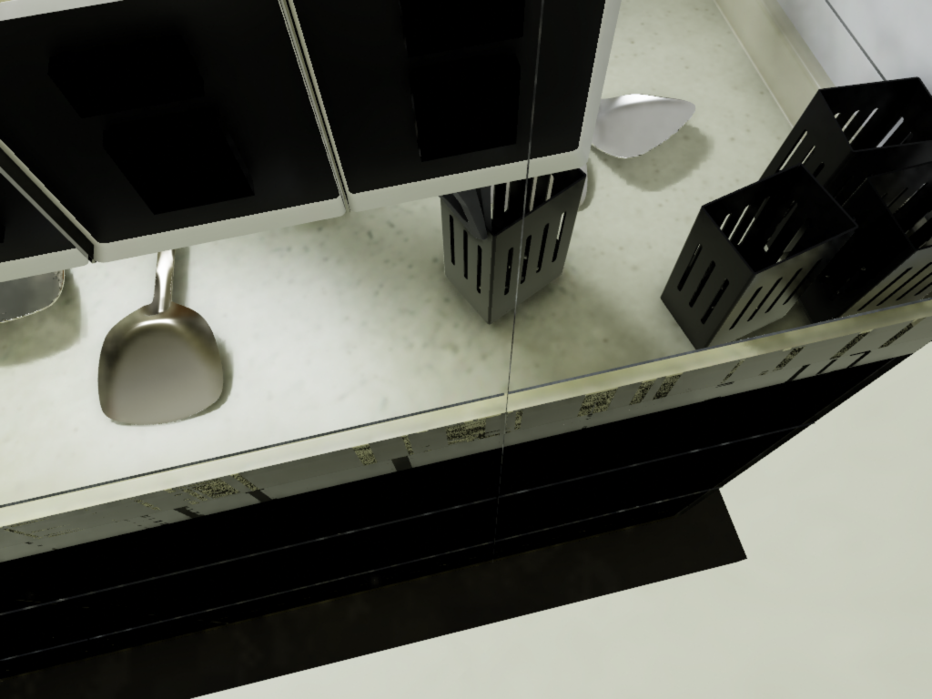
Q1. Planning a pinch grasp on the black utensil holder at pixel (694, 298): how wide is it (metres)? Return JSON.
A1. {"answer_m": 0.14}

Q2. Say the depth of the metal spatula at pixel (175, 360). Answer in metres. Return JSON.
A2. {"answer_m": 0.50}

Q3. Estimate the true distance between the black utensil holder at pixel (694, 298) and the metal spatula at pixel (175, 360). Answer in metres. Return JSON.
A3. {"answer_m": 0.43}

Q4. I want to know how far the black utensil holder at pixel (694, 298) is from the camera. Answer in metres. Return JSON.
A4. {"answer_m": 0.53}

